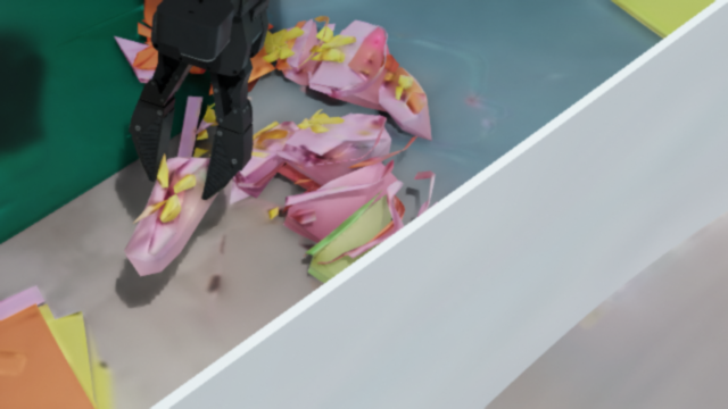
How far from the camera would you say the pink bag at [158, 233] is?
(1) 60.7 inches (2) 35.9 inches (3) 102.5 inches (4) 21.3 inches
(2) 35.9 inches
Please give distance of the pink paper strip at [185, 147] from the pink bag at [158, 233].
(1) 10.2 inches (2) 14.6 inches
(1) 10.2 inches
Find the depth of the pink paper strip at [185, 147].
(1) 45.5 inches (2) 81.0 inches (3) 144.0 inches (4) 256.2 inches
(1) 45.5 inches
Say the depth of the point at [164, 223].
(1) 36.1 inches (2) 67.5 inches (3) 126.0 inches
(1) 36.1 inches
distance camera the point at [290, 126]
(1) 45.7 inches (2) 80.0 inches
(1) 45.7 inches
